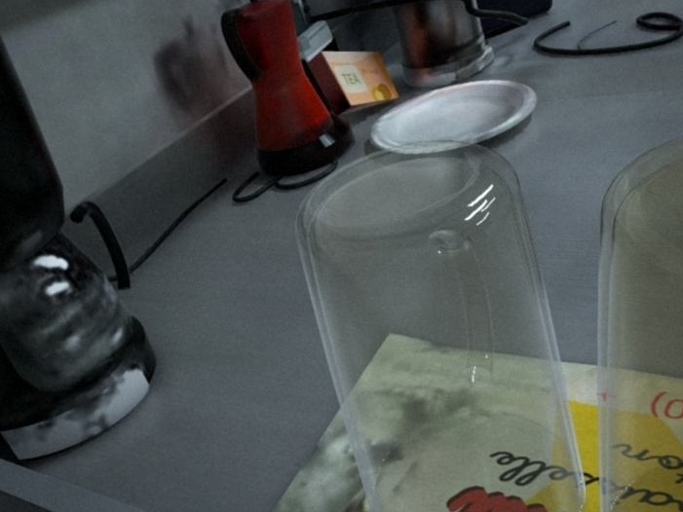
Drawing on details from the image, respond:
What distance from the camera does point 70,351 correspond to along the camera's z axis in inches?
21.20

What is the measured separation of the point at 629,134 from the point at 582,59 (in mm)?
306

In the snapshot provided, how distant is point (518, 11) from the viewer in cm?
126.6

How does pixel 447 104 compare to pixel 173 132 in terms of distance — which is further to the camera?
pixel 447 104

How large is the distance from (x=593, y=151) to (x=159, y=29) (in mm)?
578

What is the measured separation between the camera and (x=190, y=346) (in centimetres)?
63.0

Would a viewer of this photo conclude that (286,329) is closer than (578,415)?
No

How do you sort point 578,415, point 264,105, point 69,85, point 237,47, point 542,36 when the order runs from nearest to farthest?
point 578,415, point 69,85, point 237,47, point 264,105, point 542,36

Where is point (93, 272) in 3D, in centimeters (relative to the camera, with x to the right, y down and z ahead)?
(-21.4, 1.4, 55.9)

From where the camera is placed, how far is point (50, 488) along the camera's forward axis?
0.363 metres

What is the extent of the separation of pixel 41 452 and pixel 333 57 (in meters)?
0.722

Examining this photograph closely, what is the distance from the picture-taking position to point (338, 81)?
1.012 m

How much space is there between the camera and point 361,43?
4.272 feet

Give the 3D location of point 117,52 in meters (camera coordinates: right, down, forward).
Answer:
(-0.283, -0.257, 0.823)

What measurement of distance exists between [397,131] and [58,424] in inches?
24.39

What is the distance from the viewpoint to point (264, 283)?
694 mm

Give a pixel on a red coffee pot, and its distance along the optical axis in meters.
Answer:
(248, 37), 0.848 meters

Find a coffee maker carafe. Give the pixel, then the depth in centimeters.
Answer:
(69,312), 53.0 centimeters

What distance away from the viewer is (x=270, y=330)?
616 mm
